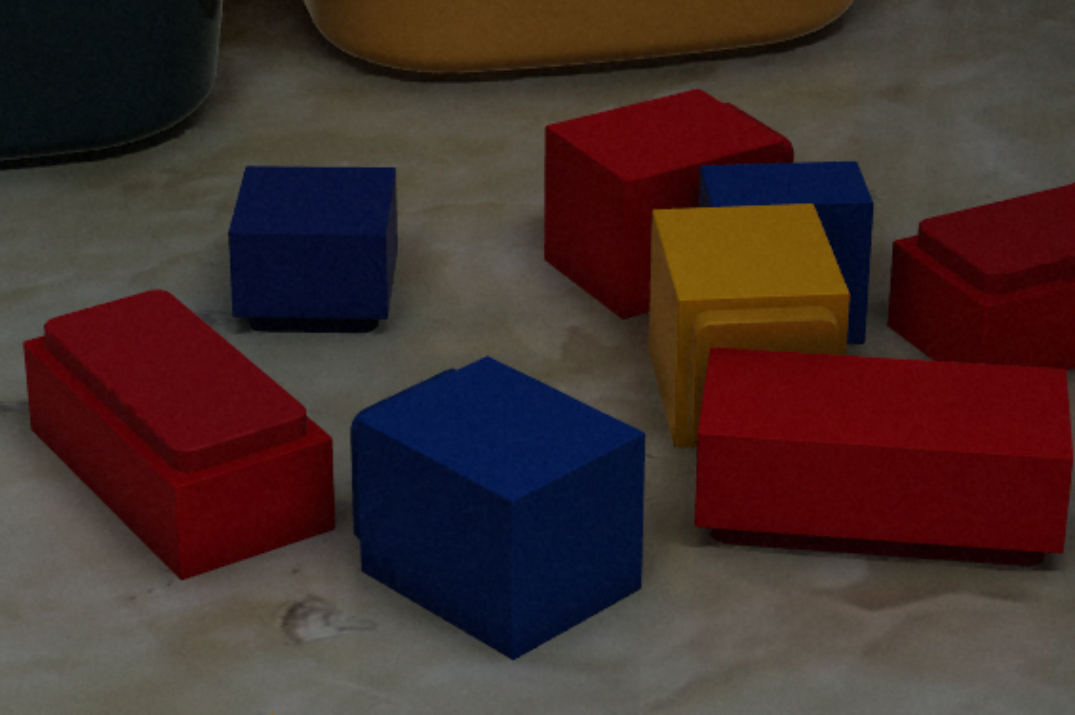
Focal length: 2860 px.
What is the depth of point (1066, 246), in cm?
55.7
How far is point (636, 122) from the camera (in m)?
0.597
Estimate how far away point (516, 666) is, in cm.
47.9
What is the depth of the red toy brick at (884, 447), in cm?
53.4
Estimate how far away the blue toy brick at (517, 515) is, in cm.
49.4
